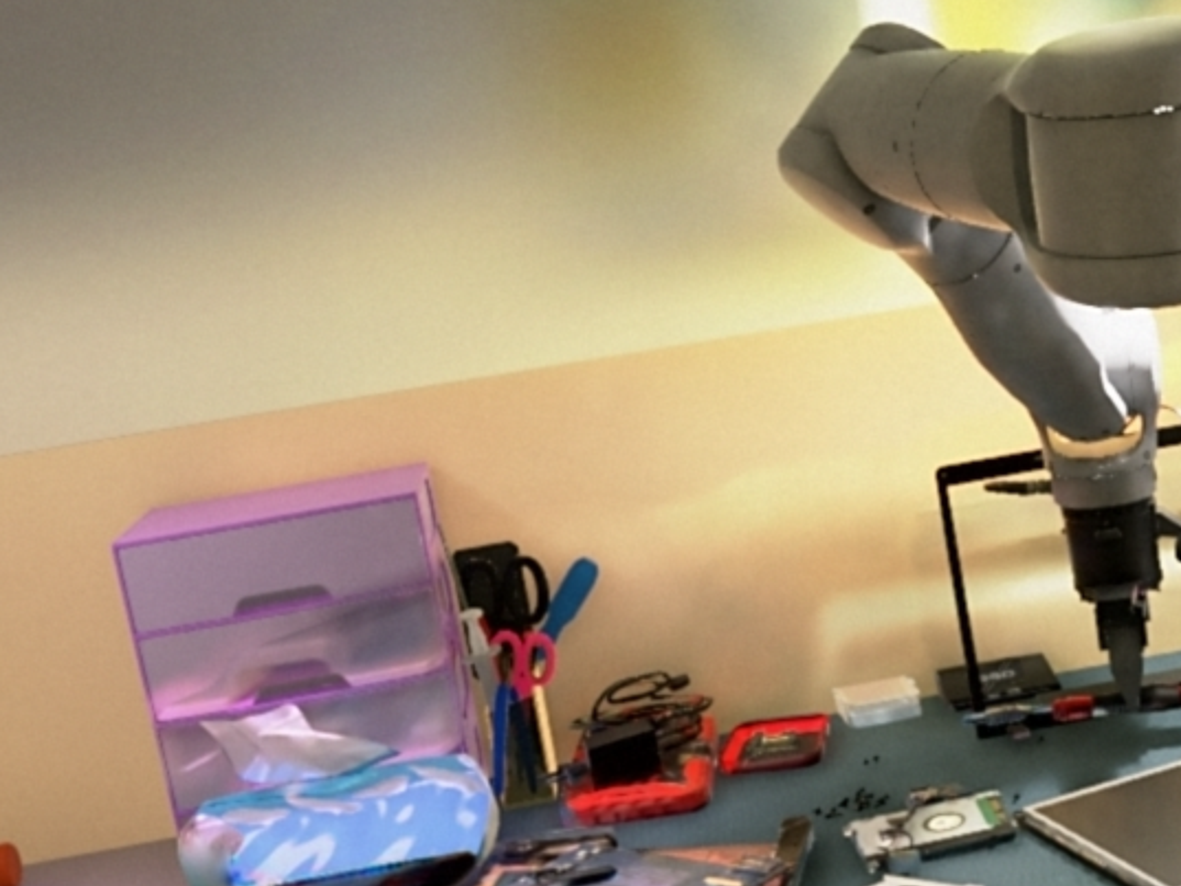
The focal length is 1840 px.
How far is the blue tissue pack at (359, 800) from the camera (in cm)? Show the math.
Real size ≈ 21.7 cm
Opposite edges: (178, 837), (483, 775)
Apparent size = √((483 - 178)² + (837 - 775)²) = 311 px
Depth = focal length × real size / apparent size = 1840 × 21.7 / 311 = 128.4 cm
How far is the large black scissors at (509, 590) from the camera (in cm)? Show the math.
Real size ≈ 7.8 cm
Opposite edges: (468, 562), (545, 616)
Apparent size = √((545 - 468)² + (616 - 562)²) = 94 px
Depth = focal length × real size / apparent size = 1840 × 7.8 / 94 = 152.7 cm
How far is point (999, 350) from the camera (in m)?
1.246
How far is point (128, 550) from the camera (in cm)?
135.8
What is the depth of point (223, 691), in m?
1.386
